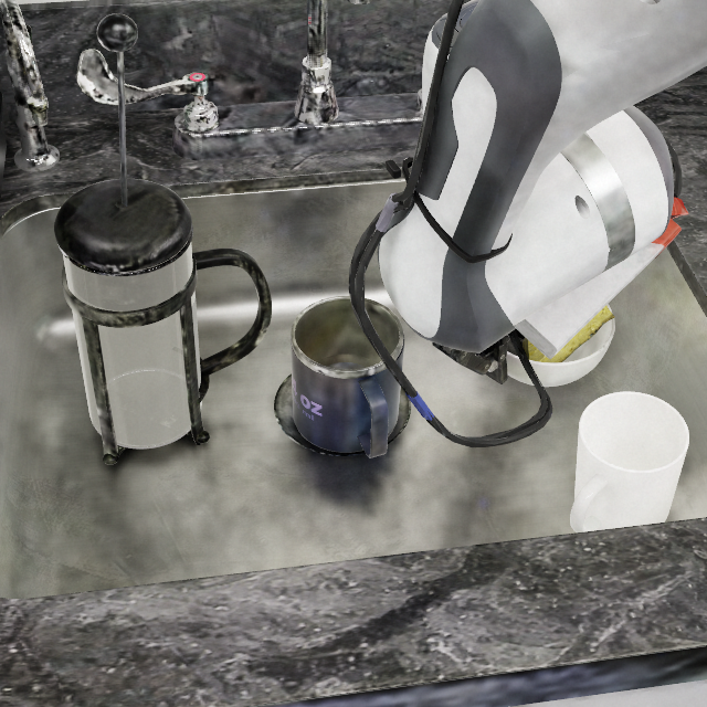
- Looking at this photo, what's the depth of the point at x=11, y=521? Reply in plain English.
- 840 millimeters.
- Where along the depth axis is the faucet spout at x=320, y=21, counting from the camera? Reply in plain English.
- Approximately 910 millimeters.
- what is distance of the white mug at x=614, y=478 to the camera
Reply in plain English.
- Approximately 802 millimeters.
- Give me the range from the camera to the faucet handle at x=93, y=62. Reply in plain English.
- 879 millimeters, roughly.
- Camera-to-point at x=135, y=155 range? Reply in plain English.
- It's about 970 millimeters away.
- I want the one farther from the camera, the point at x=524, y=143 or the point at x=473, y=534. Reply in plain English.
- The point at x=473, y=534 is further.
